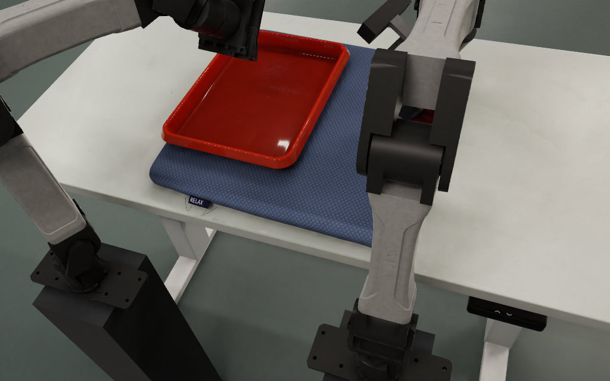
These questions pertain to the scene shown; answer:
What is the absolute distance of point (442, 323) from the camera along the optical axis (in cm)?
149.9

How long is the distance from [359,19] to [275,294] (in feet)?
4.814

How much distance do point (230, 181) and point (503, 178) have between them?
0.458 metres

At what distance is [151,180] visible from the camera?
0.941 meters

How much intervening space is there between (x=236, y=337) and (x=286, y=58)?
2.793ft

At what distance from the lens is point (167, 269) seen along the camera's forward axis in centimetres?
168.9

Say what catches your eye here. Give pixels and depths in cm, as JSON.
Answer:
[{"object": "desk control", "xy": [522, 320], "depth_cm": 74.9}, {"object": "red tray", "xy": [249, 115], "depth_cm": 97.1}]

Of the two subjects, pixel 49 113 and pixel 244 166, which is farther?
pixel 49 113

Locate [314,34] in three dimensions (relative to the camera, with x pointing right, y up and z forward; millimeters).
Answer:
(21, 353, 1178)

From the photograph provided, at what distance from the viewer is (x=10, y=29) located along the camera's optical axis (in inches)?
21.78

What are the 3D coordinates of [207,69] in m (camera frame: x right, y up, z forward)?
(-0.191, 0.237, 1.024)

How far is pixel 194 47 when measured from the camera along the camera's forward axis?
1.183 metres

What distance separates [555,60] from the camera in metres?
1.054

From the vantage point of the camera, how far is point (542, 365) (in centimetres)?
140.3

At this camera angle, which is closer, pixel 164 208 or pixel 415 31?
pixel 415 31

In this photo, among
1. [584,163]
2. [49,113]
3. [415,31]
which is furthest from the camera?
[49,113]

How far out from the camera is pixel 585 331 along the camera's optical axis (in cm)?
145.0

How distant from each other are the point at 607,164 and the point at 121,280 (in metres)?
0.838
